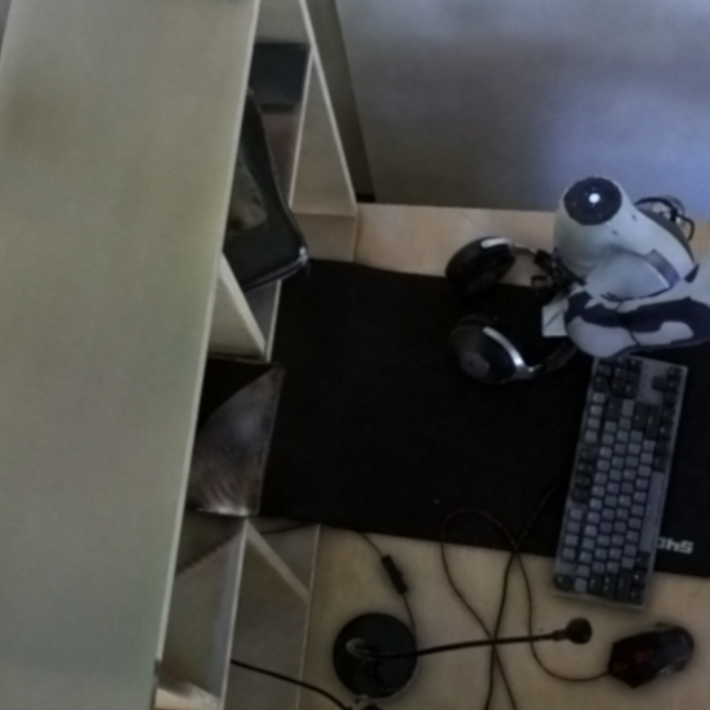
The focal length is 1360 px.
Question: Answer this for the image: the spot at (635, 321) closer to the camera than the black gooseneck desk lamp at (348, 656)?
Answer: yep

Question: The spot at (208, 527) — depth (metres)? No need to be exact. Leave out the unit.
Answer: 1.5

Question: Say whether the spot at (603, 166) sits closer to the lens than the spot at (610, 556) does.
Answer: nope

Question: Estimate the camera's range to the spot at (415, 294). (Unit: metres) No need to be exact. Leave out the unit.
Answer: 2.1

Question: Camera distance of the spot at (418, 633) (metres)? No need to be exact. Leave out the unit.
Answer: 1.9

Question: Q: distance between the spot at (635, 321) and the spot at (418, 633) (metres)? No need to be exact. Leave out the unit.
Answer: 0.6

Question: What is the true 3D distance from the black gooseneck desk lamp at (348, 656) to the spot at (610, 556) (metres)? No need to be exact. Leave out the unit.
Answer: 0.4

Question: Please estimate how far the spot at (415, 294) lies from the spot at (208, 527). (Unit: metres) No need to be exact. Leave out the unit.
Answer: 0.7

